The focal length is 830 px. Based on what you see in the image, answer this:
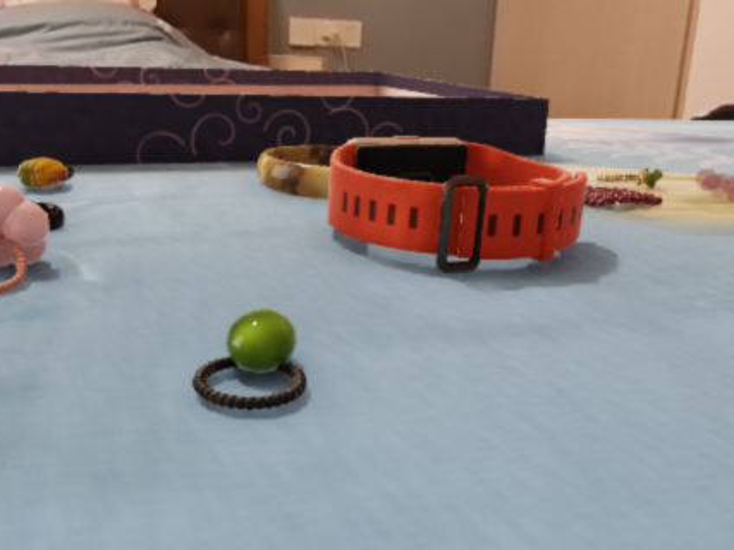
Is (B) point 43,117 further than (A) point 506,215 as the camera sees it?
Yes

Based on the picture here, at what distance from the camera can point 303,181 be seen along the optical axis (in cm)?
30.2

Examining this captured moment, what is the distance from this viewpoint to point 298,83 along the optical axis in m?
0.574

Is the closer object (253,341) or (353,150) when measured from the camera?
(253,341)

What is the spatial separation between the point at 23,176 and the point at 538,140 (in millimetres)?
279

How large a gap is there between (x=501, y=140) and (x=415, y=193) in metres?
0.239

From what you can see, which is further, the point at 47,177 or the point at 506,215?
the point at 47,177

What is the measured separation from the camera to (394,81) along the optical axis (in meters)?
0.586

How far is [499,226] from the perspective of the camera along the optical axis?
21.7 cm

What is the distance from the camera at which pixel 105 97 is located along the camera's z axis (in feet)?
1.114

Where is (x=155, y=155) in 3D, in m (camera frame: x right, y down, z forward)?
(-0.092, -0.052, 0.356)

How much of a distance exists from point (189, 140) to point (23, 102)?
0.070m

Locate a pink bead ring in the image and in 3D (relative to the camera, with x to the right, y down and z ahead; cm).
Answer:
(7, 224), at (-8.4, -1.2, 19.1)

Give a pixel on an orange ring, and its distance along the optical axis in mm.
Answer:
[45,176], 282 mm

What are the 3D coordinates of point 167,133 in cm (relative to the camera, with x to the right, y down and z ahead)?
(-8.6, -6.1, 35.6)

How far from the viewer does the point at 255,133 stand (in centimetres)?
37.5

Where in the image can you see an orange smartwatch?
[420, 203]

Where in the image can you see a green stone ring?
[263, 332]

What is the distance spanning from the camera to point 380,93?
60.4 centimetres

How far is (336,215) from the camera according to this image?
0.239 metres

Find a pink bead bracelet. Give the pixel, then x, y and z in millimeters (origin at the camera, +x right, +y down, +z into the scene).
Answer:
(722, 184), at (151, -38, 356)

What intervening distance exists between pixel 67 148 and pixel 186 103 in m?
0.054
